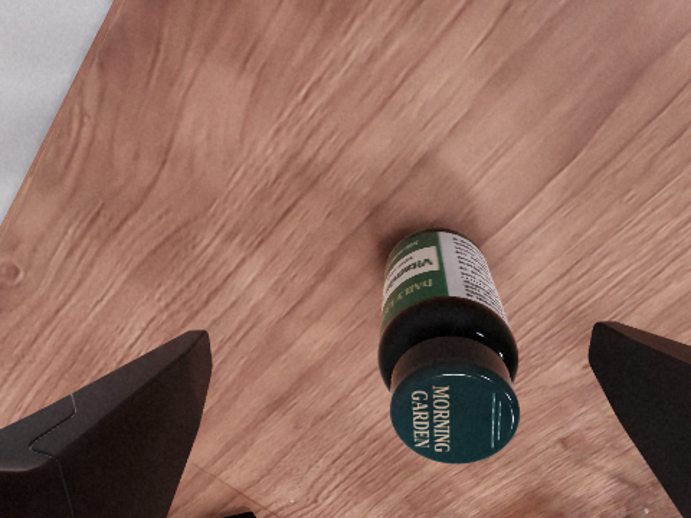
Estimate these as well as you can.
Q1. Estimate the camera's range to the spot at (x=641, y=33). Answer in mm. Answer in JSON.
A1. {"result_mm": 194}

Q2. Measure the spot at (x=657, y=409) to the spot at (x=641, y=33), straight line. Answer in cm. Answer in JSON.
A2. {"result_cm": 16.7}

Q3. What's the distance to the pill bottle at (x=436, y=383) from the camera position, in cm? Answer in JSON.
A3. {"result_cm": 14.2}

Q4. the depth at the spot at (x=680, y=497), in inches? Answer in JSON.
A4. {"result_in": 3.4}

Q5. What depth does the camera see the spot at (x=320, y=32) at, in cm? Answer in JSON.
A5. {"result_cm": 20.6}

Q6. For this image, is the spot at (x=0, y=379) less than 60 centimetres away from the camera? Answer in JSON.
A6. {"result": true}

